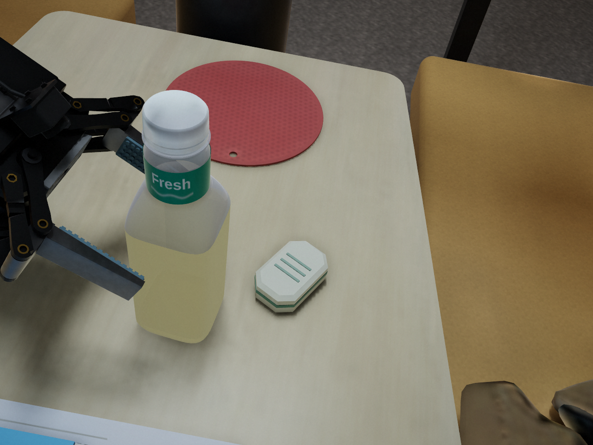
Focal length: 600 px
- viewer distance to the pale yellow drink bottle at (197, 209): 14.5 inches
- more remote of the spot at pixel (484, 140) and the small white case at (284, 276): The spot at pixel (484, 140)
- depth of the spot at pixel (91, 8): 49.8 inches
- the spot at pixel (381, 439) z-depth: 17.2 inches
